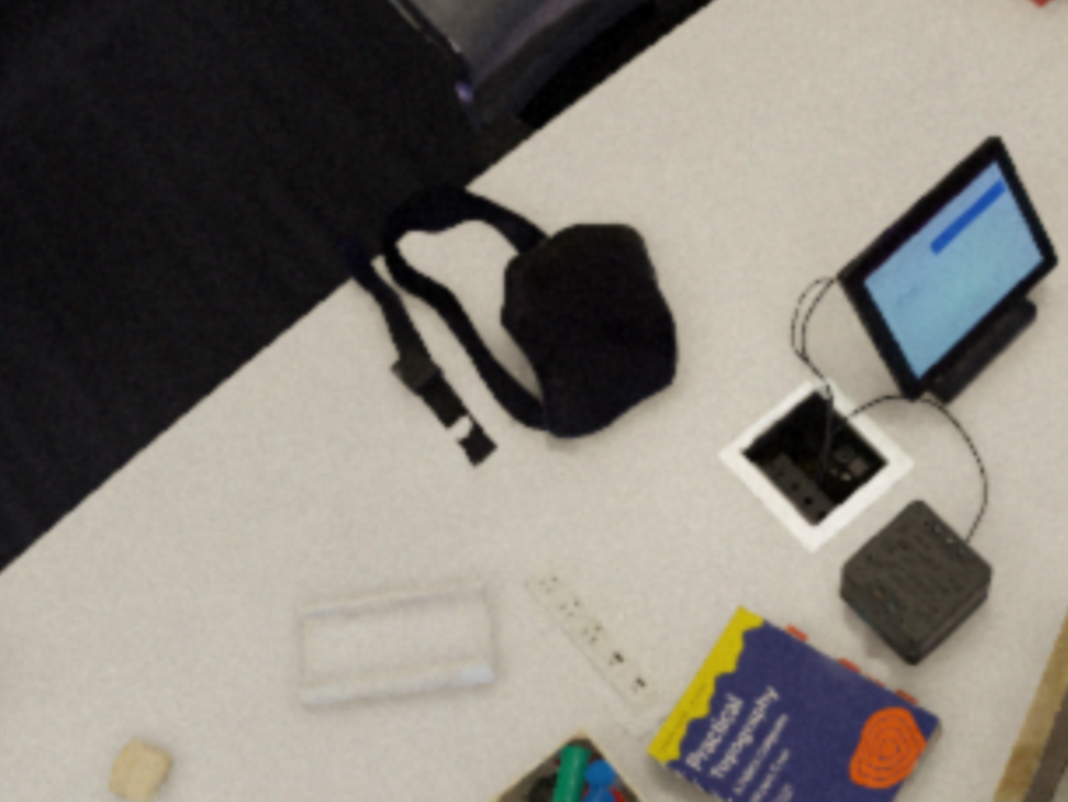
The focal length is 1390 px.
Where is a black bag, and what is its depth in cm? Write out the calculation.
Pixel: (590, 327)
Opposite edges: (466, 352), (618, 224)
Span in the image = sqrt((618 - 466)^2 + (352 - 224)^2) = 199 px
Actual span ≈ 23.9 cm
Distance = focal length * actual span / span in the image = 1390 * 23.9 / 199 = 166.9 cm
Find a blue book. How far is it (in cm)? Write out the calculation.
Pixel: (758, 709)
Opposite edges: (697, 674), (899, 801)
Span in the image = sqrt((899 - 697)^2 + (801 - 674)^2) = 239 px
Actual span ≈ 24.5 cm
Distance = focal length * actual span / span in the image = 1390 * 24.5 / 239 = 142.5 cm
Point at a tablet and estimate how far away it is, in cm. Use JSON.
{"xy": [982, 215], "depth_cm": 143.5}
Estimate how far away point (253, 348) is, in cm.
267.7
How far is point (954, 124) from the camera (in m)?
1.66
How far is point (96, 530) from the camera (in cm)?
169.0
